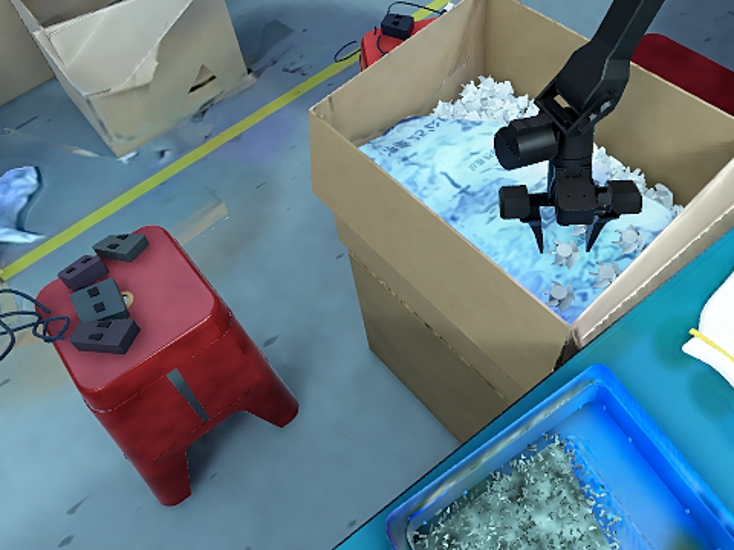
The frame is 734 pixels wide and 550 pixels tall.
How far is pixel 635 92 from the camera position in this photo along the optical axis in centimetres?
106.6

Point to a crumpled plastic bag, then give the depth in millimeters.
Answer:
[14,197], 2055 millimeters

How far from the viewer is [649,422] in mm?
714

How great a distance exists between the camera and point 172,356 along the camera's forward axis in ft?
4.008

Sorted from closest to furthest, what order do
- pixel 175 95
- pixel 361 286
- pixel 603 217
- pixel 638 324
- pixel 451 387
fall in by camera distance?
pixel 638 324, pixel 603 217, pixel 451 387, pixel 361 286, pixel 175 95

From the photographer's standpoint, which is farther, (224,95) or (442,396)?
(224,95)

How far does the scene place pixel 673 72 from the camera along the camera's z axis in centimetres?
145.4

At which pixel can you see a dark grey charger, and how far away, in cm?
[116, 243], 131.0 cm

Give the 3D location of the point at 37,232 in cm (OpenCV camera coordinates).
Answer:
(-97.3, -12.4, 200.3)

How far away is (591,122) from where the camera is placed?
857mm

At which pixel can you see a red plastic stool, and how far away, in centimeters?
[181, 312], 124.0 centimeters

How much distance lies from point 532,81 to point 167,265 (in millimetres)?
750

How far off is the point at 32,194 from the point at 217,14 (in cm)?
78.9

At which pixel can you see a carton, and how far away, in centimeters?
[387,318], 138.9 centimeters

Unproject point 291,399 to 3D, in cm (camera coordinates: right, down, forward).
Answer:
(-17.1, 28.2, 155.7)

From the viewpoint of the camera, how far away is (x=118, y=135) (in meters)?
2.088

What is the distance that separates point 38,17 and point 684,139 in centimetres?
197.0

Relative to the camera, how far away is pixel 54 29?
1809mm

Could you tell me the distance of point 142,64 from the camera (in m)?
1.992

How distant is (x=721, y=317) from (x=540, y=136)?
11.75 inches

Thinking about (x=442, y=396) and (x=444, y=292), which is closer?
(x=444, y=292)
